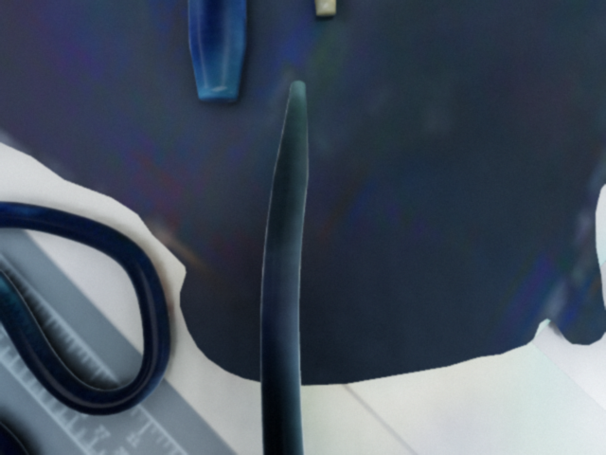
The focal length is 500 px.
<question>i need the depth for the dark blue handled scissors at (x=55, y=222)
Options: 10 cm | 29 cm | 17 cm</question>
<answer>17 cm</answer>
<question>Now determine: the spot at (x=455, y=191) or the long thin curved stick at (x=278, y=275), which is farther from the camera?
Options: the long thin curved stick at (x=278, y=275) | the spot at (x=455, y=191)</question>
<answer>the spot at (x=455, y=191)</answer>
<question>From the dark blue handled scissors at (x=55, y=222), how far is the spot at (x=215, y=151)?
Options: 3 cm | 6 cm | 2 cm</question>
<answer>6 cm</answer>
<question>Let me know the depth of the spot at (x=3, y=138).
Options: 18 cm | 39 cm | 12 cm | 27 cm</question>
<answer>18 cm</answer>
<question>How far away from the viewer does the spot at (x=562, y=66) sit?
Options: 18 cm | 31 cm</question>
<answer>18 cm</answer>
